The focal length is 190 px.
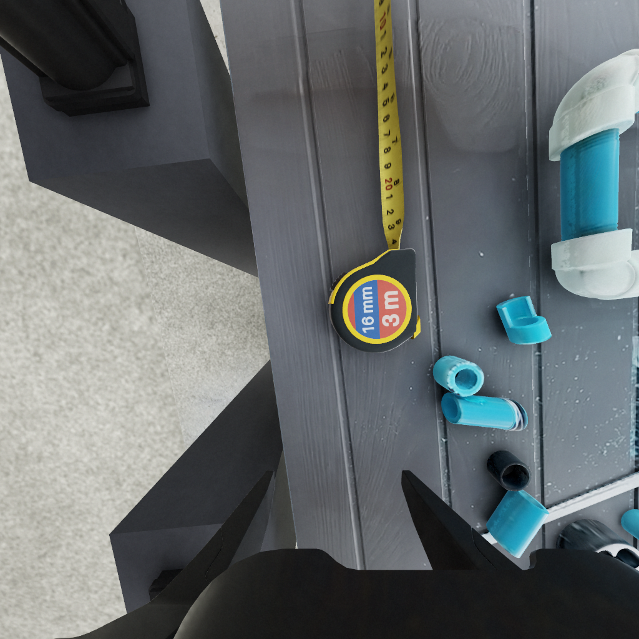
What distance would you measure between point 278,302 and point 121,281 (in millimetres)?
1134

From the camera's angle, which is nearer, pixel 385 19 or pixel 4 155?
pixel 385 19

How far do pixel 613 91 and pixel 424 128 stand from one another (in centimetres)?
9.1

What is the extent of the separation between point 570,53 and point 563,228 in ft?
0.414

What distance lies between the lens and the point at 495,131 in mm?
137

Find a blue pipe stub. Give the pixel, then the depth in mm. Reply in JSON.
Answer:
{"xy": [499, 408], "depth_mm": 135}

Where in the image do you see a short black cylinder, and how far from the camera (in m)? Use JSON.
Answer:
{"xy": [518, 482], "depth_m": 0.151}

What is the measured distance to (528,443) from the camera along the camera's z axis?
157 mm

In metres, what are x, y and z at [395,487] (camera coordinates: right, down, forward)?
(0.065, 0.143, 0.161)

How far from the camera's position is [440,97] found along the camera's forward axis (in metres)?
0.136

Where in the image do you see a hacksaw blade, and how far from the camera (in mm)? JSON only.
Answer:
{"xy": [606, 490], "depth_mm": 158}

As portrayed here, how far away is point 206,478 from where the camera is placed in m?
0.214

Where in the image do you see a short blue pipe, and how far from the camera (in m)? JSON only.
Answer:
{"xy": [512, 521], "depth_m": 0.145}

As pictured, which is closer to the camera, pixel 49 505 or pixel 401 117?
pixel 401 117

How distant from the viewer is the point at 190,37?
135 millimetres

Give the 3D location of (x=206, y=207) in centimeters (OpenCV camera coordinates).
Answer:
(-12.2, -12.2, 20.5)

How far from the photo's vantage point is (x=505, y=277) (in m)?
0.146

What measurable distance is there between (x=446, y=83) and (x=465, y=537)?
0.853ft

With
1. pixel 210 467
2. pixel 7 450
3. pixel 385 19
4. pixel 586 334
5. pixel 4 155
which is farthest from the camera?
pixel 7 450

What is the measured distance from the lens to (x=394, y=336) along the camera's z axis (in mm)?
116

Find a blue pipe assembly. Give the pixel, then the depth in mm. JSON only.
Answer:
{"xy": [590, 216], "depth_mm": 115}

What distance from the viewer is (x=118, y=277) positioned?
0.857m

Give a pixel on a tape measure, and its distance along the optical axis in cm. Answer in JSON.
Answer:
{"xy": [380, 296], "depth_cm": 11.4}
